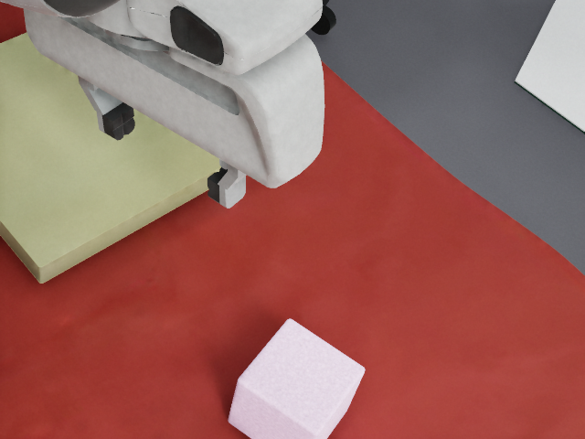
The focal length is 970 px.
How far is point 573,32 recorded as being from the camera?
2.109m

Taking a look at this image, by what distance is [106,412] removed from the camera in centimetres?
62.3

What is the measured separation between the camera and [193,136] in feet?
1.728

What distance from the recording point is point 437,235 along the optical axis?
755 millimetres

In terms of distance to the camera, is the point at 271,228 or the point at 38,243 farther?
the point at 271,228

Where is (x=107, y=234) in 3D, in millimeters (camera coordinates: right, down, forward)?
(-131, 11, 687)

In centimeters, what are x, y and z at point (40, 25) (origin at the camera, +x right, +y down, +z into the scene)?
(-14.7, -11.4, 56.7)

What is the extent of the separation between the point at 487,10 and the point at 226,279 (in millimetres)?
1581

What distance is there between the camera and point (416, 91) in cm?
193.1

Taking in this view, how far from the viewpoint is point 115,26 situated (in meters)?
0.475

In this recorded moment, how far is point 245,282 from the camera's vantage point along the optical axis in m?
0.700

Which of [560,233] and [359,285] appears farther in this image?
[560,233]

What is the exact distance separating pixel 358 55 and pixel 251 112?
152.9 centimetres

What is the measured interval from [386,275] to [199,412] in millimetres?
180

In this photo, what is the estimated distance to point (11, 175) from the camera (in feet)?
2.293

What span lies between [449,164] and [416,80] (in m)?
0.221

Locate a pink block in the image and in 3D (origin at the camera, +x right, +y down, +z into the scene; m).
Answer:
(293, 383), at (0.001, 0.100, 0.591)

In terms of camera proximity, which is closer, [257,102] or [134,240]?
[257,102]
